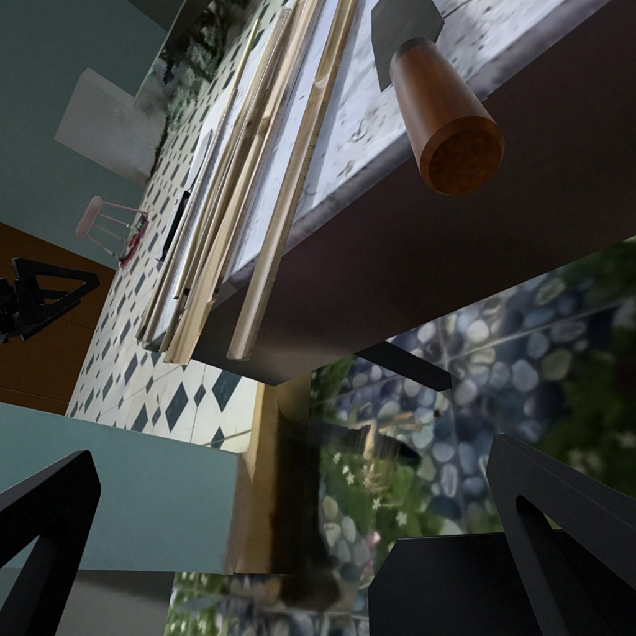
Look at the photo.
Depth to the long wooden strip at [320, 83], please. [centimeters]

40.0 cm

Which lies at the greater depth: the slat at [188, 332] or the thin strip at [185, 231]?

the thin strip

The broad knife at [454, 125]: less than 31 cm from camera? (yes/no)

yes

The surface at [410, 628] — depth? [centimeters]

53.0 cm

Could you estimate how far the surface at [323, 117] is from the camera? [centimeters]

36.8 cm

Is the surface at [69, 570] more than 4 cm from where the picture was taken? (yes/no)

yes

